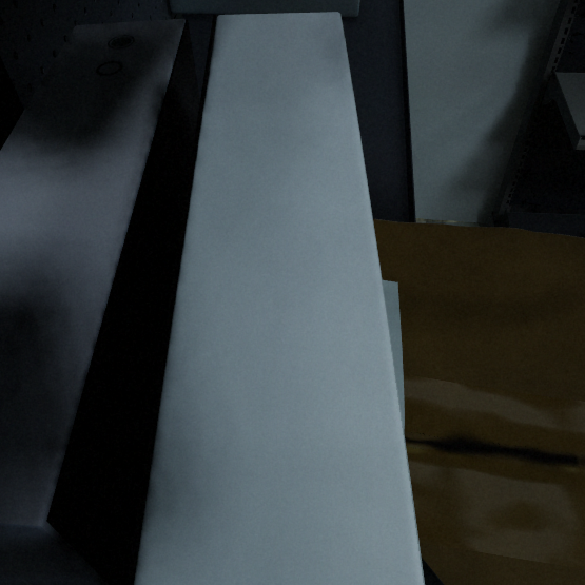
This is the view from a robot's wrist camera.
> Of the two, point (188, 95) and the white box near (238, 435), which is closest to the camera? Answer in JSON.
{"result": "white box near (238, 435)"}
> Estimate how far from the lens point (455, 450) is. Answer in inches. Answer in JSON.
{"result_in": 7.8}
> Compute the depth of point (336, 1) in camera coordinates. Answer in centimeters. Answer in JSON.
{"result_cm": 66.0}
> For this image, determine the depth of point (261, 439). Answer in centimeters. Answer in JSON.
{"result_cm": 6.9}
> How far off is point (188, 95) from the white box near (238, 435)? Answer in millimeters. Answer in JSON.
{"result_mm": 161}
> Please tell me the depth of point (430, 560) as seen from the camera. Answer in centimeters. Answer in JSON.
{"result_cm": 17.7}
